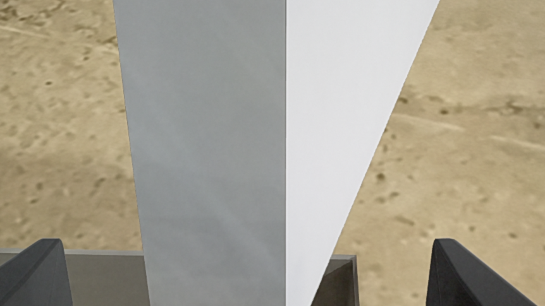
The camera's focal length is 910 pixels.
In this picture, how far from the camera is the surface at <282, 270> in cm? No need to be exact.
Approximately 15 centimeters.
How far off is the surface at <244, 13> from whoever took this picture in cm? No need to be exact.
Approximately 12 centimeters.
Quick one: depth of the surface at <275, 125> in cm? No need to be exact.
Approximately 13 centimeters.
